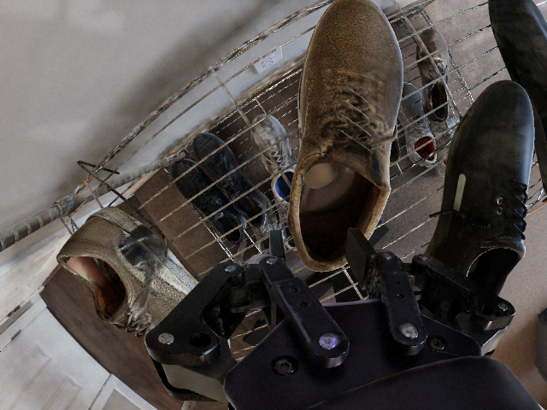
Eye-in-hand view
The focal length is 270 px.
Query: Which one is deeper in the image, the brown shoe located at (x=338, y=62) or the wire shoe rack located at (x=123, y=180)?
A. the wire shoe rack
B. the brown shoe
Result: A
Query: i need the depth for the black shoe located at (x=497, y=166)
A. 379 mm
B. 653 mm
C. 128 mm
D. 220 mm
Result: D
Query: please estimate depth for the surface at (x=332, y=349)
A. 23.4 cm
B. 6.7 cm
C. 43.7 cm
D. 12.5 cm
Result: B
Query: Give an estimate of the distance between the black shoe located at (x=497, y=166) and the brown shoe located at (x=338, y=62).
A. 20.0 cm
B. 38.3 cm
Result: A
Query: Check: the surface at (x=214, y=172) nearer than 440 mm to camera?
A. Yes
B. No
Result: B
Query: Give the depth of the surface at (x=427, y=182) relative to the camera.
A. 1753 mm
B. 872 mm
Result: B
